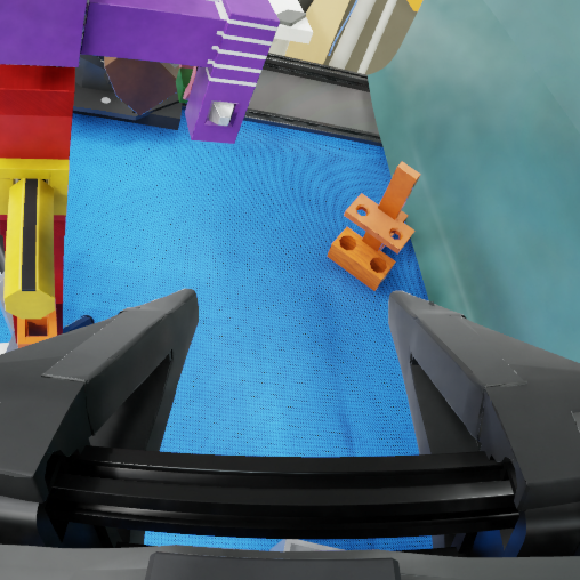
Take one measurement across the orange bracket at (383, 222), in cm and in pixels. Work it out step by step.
Real size ≈ 6.2 cm
Opposite edges: (352, 202), (408, 239)
Size in the image = √((408 − 352)² + (239 − 202)²) = 67 px
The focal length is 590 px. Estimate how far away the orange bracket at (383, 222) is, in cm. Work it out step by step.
Depth = focal length × real size / size in the image = 590 × 6.2 / 67 = 54.6 cm
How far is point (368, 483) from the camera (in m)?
0.087
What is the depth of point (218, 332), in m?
0.502
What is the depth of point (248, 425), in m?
0.449
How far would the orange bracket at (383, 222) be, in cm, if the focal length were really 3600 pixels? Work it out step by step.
Depth = focal length × real size / size in the image = 3600 × 6.2 / 67 = 333.1 cm
